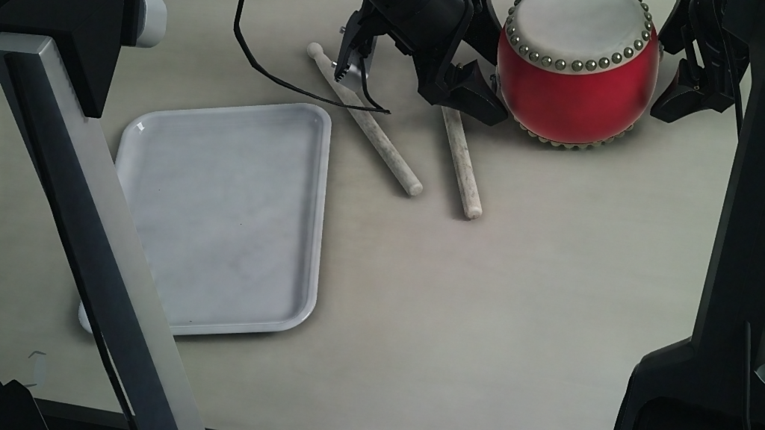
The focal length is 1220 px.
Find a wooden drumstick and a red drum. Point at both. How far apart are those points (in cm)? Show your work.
Wooden drumstick: at (397, 166), depth ≈ 106.6 cm
Red drum: at (578, 48), depth ≈ 100.3 cm
Offset across the image ≈ 17.6 cm
Depth offset = 106.6 - 100.3 = 6.3 cm
Total distance = √(offset across the image² + depth offset²) = √(17.6² + 6.3²) = 18.7 cm
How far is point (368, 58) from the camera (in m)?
1.073
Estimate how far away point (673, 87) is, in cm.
100.7
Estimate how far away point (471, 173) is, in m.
1.051
